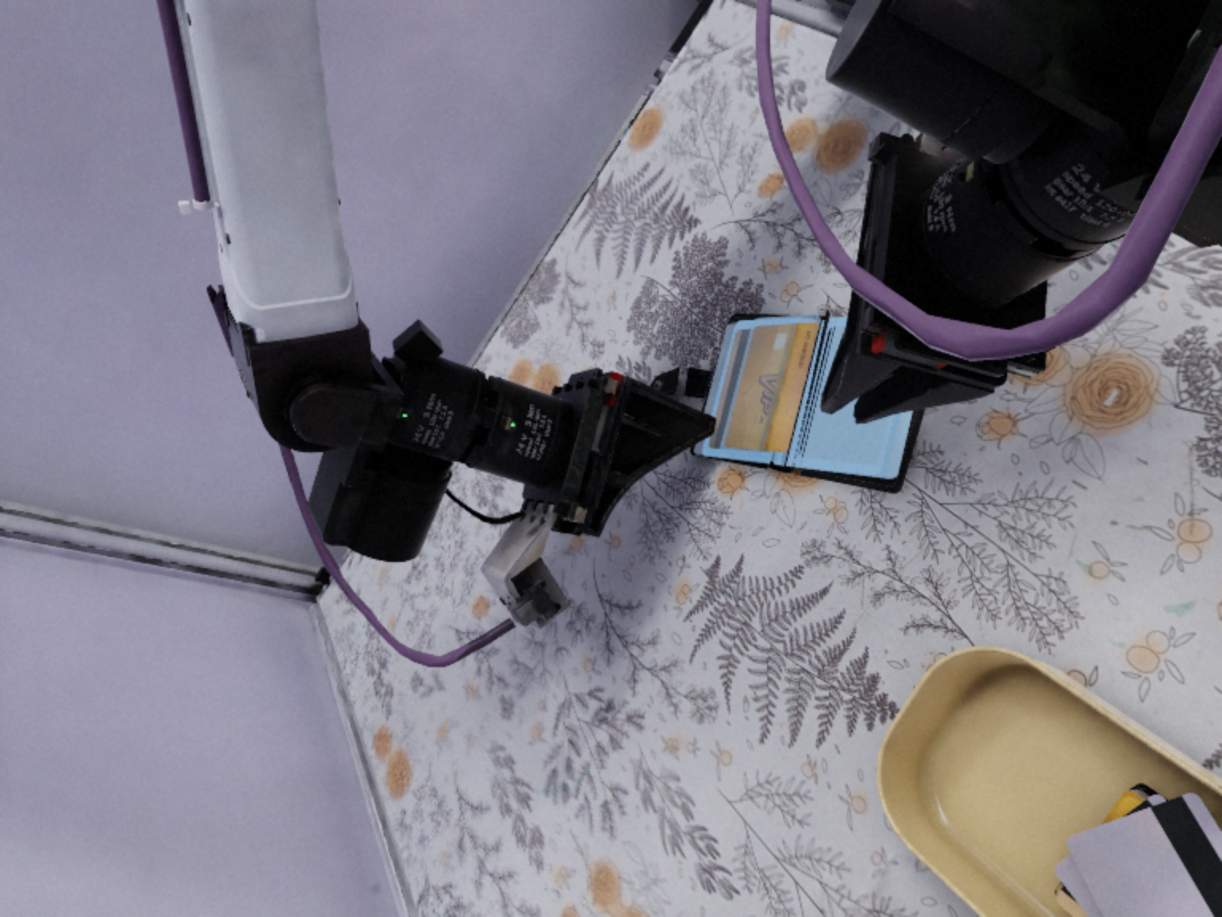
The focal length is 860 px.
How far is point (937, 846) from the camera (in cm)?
40.0
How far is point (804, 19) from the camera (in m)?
0.650
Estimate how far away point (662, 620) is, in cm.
58.3
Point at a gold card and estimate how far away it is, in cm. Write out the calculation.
Location: (791, 381)
Edge pixels: (775, 451), (808, 323)
Span in the image = √((808 − 775)² + (451 − 323)²) = 132 px
Physical span ≈ 8.5 cm
Distance = focal length × physical span / span in the image = 860 × 8.5 / 132 = 55.4 cm
